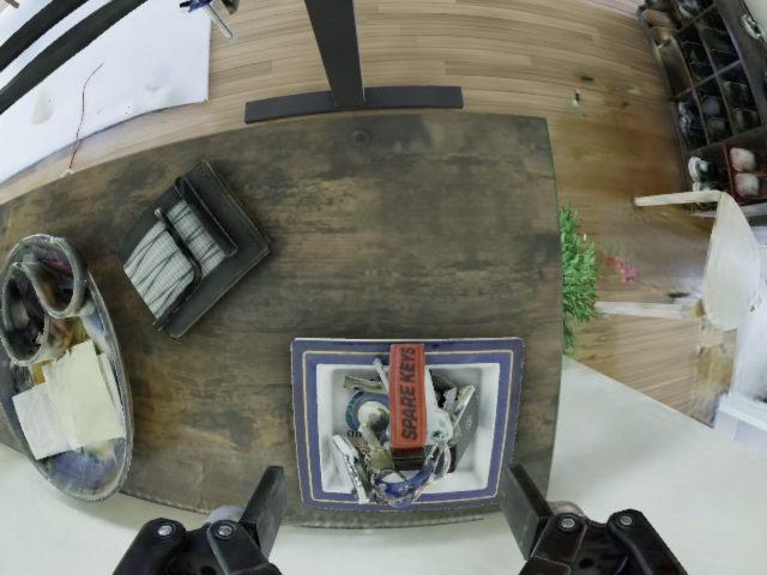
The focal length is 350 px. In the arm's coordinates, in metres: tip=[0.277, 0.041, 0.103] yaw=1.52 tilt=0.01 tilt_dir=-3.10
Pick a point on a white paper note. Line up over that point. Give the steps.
White paper note: at (30, 403)
Spot straight below the gripper: (392, 425)
Offset right in the image ≈ -0.410 m
Offset up in the image ≈ -0.059 m (as if seen from straight overhead; perspective puts the point's pixel above the landing spot)
Image right, in the arm's axes = (cos(yaw), sin(yaw)) = (cos(1.52), sin(1.52)) = (0.051, 0.999)
Image up, in the arm's axes = (-sin(yaw), cos(yaw)) = (-0.999, 0.051)
Move = offset right * image right + offset up * image up = -0.410 * (0.051, 0.999) + (-0.059) * (-0.999, 0.051) = (0.038, -0.413) m
Target = tip + move = (0.277, 0.041) + (0.038, -0.413) = (0.315, -0.372) m
Length of the move = sqrt(0.038^2 + (-0.413)^2) = 0.415 m
Already lined up (within 0.02 m)? 0.415 >= 0.02, so no
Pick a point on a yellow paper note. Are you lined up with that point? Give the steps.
Yellow paper note: at (73, 404)
Spot straight below the gripper: (392, 425)
Offset right in the image ≈ -0.307 m
Offset up in the image ≈ -0.041 m (as if seen from straight overhead; perspective puts the point's pixel above the landing spot)
Image right, in the arm's axes = (cos(yaw), sin(yaw)) = (cos(1.52), sin(1.52)) = (0.051, 0.999)
Image up, in the arm's axes = (-sin(yaw), cos(yaw)) = (-0.999, 0.051)
Move = offset right * image right + offset up * image up = -0.307 * (0.051, 0.999) + (-0.041) * (-0.999, 0.051) = (0.025, -0.309) m
Target = tip + move = (0.277, 0.041) + (0.025, -0.309) = (0.302, -0.268) m
Length of the move = sqrt(0.025^2 + (-0.309)^2) = 0.310 m
Lined up (within 0.02 m)? 0.310 >= 0.02, so no
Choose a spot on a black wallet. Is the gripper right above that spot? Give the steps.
Black wallet: at (156, 253)
Spot straight below the gripper: (392, 425)
Offset right in the image ≈ -0.177 m
Offset up in the image ≈ 0.100 m
Image right, in the arm's axes = (cos(yaw), sin(yaw)) = (cos(1.52), sin(1.52)) = (0.051, 0.999)
Image up, in the arm's axes = (-sin(yaw), cos(yaw)) = (-0.999, 0.051)
Move = offset right * image right + offset up * image up = -0.177 * (0.051, 0.999) + 0.100 * (-0.999, 0.051) = (-0.109, -0.172) m
Target = tip + move = (0.277, 0.041) + (-0.109, -0.172) = (0.168, -0.131) m
Length of the move = sqrt((-0.109)^2 + (-0.172)^2) = 0.204 m
Lined up (within 0.02 m)? 0.204 >= 0.02, so no
